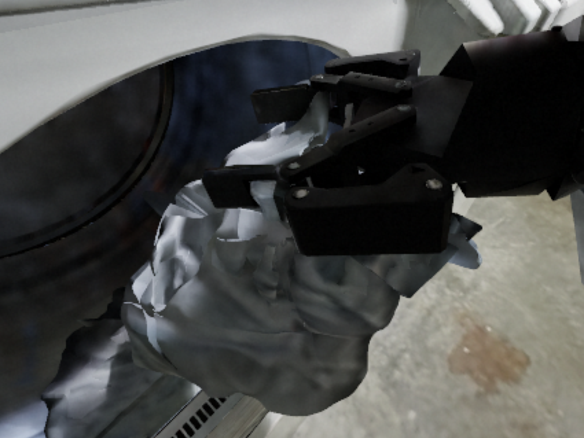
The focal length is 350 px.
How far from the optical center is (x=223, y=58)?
62.5cm

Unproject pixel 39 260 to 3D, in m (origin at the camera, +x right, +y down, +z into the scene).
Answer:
(-0.526, 0.083, 0.722)

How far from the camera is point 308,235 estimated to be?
0.439ft

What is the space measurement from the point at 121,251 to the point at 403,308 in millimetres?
794

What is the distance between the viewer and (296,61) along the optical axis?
499 mm

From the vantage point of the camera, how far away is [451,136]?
134mm

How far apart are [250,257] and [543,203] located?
175.9 centimetres

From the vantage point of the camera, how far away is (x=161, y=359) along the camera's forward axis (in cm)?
26.2

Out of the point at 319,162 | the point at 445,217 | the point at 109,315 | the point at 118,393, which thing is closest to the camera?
the point at 445,217

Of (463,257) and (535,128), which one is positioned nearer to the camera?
(535,128)

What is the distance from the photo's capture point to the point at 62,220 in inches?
30.10

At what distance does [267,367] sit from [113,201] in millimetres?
707

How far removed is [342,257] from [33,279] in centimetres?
71.8

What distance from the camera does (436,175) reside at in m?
0.12

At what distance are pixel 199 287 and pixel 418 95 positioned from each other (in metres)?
0.17

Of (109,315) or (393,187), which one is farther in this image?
(109,315)

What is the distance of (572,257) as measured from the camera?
1328mm

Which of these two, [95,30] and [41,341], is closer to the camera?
[95,30]

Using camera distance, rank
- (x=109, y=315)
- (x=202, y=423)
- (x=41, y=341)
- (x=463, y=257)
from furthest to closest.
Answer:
(x=41, y=341), (x=109, y=315), (x=202, y=423), (x=463, y=257)

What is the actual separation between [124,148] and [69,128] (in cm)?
13.1

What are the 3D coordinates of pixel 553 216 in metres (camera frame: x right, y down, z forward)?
(1.108, -0.017, 1.493)

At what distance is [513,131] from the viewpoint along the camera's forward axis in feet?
0.42

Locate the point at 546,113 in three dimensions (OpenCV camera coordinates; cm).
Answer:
(9.2, -3.9, 12.6)
